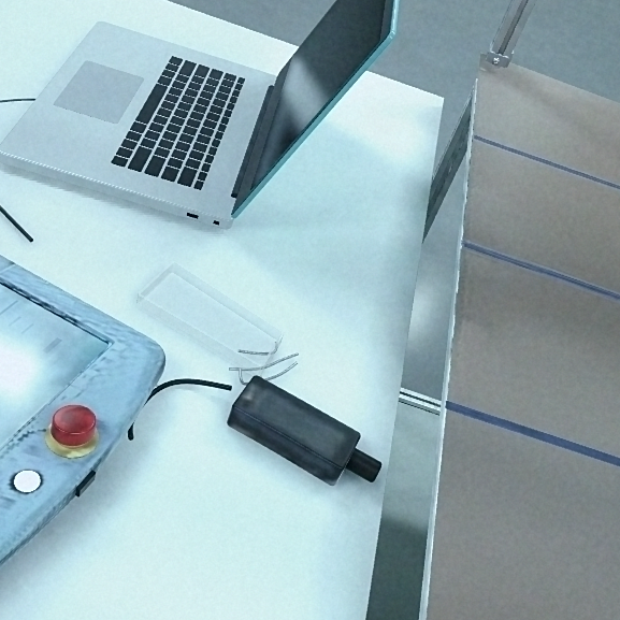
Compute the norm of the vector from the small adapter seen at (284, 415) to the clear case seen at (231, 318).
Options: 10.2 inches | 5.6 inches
5.6 inches
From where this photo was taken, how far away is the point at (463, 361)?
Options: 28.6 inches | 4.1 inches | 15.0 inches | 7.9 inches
28.6 inches
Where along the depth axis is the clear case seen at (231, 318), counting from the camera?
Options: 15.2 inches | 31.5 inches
31.5 inches
